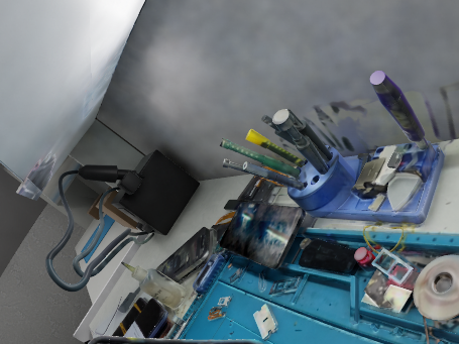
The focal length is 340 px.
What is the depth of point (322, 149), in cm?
31.4
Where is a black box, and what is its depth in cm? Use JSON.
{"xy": [153, 210], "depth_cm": 72.4}
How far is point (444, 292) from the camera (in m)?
0.164
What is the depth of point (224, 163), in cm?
34.6
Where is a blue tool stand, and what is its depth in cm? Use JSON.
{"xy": [410, 176], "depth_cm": 24.9}
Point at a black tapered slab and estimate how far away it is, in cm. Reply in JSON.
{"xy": [332, 261], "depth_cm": 28.8}
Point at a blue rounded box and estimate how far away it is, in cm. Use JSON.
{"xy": [215, 258], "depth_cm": 47.5}
